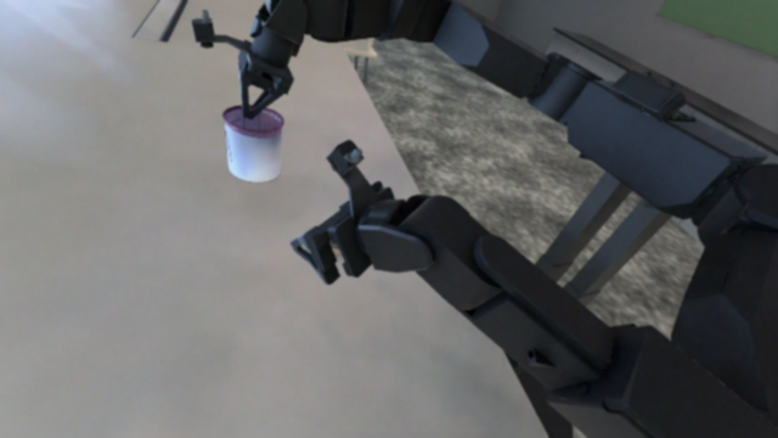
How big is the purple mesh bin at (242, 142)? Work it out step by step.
True size: about 8.3 cm
Edge pixels: (226, 142), (281, 146)
Size in pixels = sqrt((281 - 226)^2 + (146 - 142)^2) = 55 px
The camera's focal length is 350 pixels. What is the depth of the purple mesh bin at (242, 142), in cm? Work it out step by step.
Depth = focal length * true size / size in pixels = 350 * 8.3 / 55 = 52.8 cm
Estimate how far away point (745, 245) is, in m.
0.427
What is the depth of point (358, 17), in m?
0.551
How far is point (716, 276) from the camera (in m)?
0.416
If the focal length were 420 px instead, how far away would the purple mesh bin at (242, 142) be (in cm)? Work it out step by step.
Depth = focal length * true size / size in pixels = 420 * 8.3 / 55 = 63.4 cm
